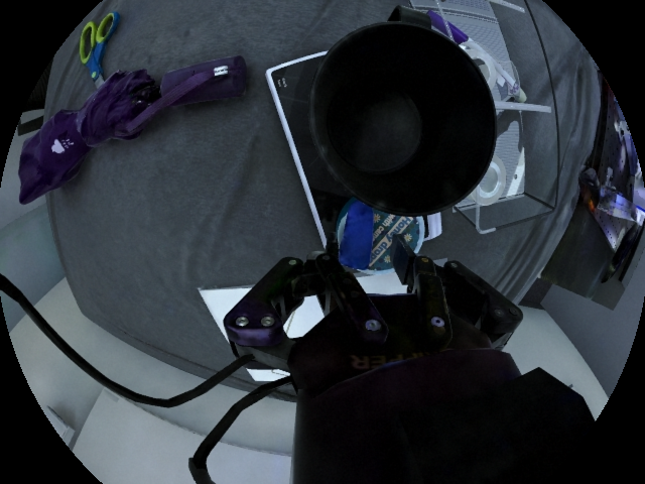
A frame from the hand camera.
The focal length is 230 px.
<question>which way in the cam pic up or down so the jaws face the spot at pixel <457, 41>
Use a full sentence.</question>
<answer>To point straight at the spot at pixel <457, 41>, the robot's hand shifts in its camera picture up.</answer>
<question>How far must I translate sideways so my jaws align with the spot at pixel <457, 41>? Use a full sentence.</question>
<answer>To be in line with the spot at pixel <457, 41>, the fingertips should slide 94 mm to the right.</answer>
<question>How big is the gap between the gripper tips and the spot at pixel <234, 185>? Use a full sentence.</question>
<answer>The Euclidean distance from the gripper fingertips to the spot at pixel <234, 185> is 134 mm.</answer>
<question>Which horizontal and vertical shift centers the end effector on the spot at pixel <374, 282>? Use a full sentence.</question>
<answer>Pointing the fingers straight at the spot at pixel <374, 282> calls for a shift of 25 mm to the right and 74 mm down.</answer>
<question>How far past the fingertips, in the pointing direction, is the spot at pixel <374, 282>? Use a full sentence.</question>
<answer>The approach depth from the fingertips to the spot at pixel <374, 282> is about 51 mm.</answer>
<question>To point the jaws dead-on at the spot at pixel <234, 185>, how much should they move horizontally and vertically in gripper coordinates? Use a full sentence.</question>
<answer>The gripper should go 119 mm to the left and 38 mm up.</answer>
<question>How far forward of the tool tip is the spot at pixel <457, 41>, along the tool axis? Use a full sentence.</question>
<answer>Moving straight along its axis, the tool tip reaches the level of the spot at pixel <457, 41> after 42 mm.</answer>
